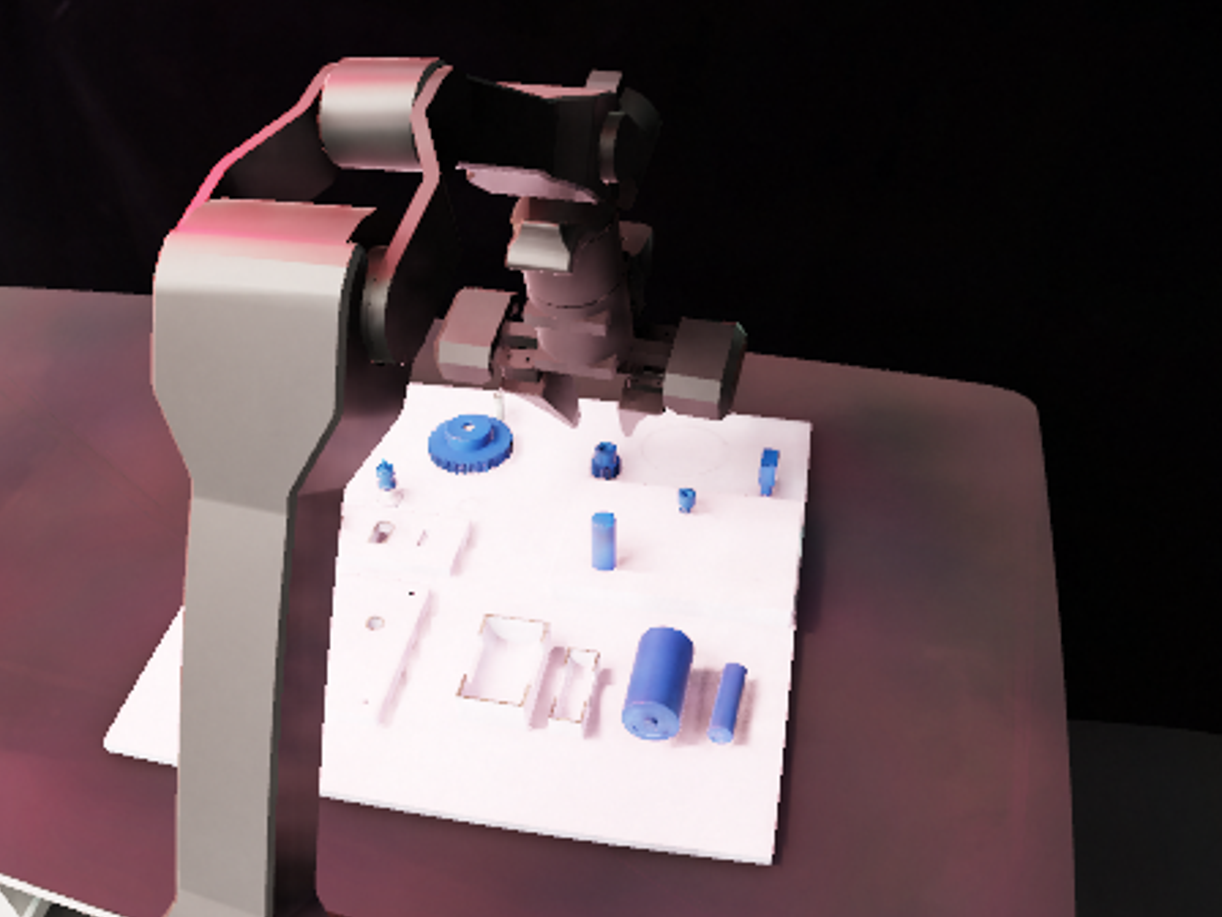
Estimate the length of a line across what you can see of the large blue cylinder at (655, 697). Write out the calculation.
True span ≈ 6.4 cm
Edges: (647, 739), (669, 627)
Apparent span = √((669 − 647)² + (739 − 627)²) = 114 px
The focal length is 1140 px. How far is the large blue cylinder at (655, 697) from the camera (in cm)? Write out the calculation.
Distance = focal length × true span / apparent span = 1140 × 6.4 / 114 = 64.0 cm
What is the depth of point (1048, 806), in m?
0.592
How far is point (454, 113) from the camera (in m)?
0.371
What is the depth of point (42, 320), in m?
0.981
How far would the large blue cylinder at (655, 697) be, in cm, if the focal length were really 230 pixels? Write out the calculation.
Distance = focal length × true span / apparent span = 230 × 6.4 / 114 = 12.9 cm
